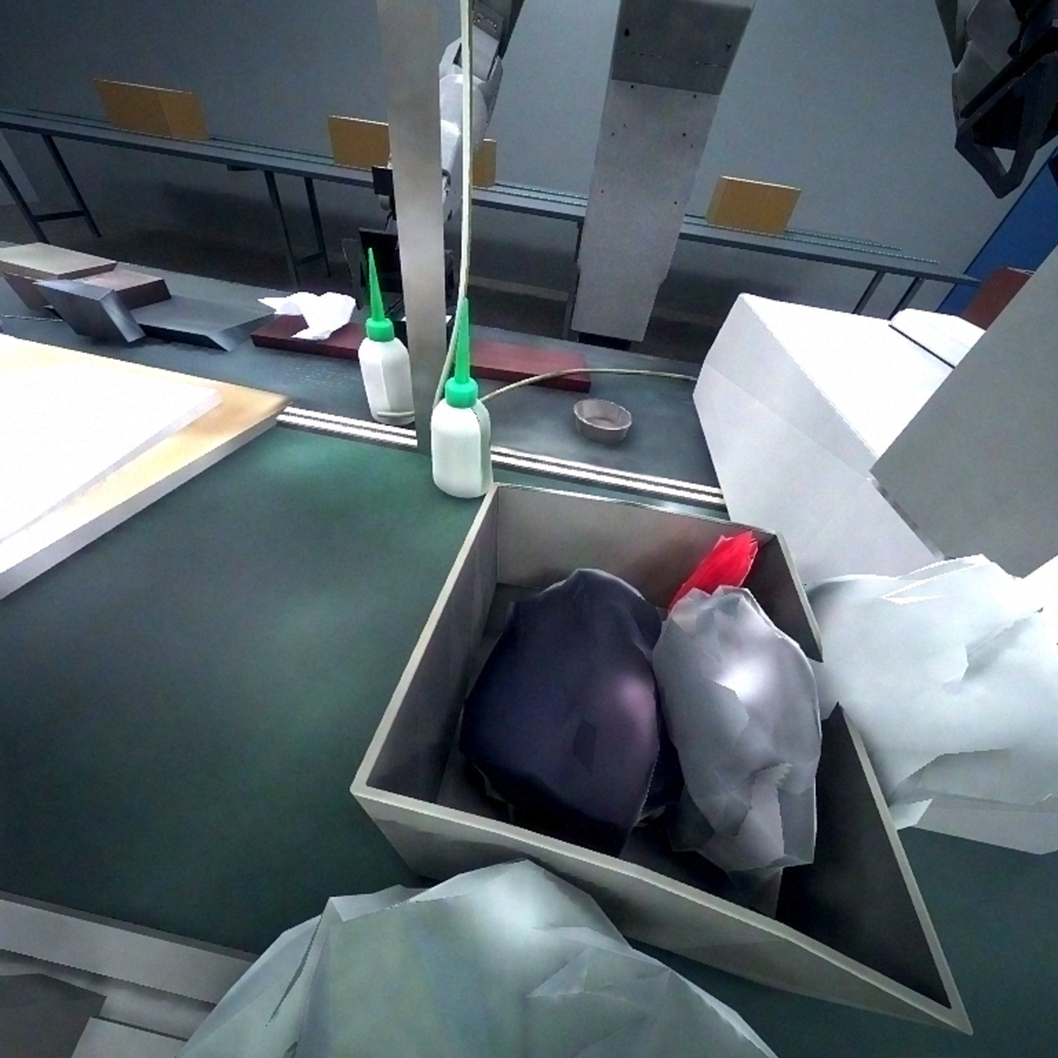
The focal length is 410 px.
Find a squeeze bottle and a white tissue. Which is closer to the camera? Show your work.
Squeeze bottle: at (451, 463), depth ≈ 39.0 cm
White tissue: at (331, 312), depth ≈ 61.6 cm
Depths: 39.0 < 61.6
Closer: squeeze bottle
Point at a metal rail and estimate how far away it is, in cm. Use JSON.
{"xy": [522, 463], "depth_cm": 47.0}
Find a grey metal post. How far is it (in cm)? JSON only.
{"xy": [419, 178], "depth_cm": 29.9}
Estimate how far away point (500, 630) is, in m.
0.31
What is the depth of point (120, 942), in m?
0.18
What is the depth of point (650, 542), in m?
0.28
